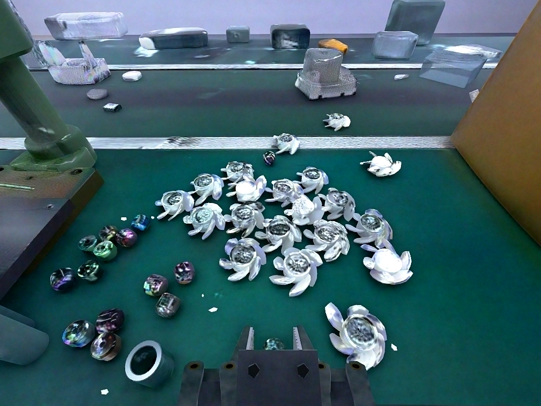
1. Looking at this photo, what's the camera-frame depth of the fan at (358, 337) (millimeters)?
194 mm.
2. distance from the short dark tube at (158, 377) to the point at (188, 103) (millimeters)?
539 mm.
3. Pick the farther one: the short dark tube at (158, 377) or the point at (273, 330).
The point at (273, 330).
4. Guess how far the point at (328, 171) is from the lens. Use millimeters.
367 mm.
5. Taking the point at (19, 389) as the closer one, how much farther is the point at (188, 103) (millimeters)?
372 mm.
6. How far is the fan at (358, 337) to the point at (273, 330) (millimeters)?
72 mm.
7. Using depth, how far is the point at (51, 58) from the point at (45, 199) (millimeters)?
574 mm.
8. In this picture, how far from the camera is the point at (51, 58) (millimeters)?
600 mm.
